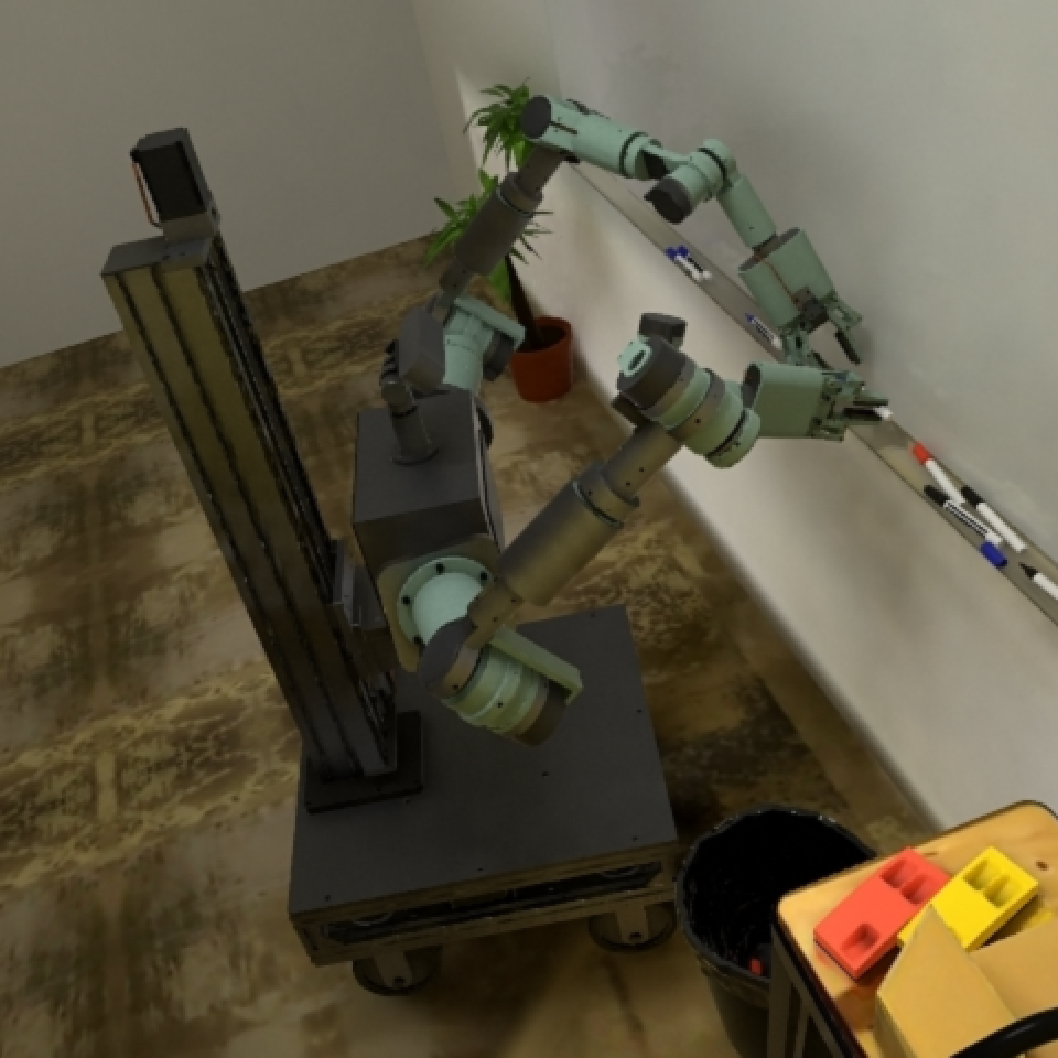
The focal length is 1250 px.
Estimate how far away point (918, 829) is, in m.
2.17
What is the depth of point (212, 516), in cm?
165.8
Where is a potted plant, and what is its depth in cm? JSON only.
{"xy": [530, 362], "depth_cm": 341.2}
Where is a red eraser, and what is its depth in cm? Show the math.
Location: (860, 913)
Opposite edges: (859, 886), (903, 929)
Size in the image = sqrt((903 - 859)**2 + (929 - 886)**2) = 62 px
Physical size ~ 5.8 cm
Distance from the camera = focal length * physical size / size in the image = 1250 * 5.8 / 62 = 116.9 cm
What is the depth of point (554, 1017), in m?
2.01
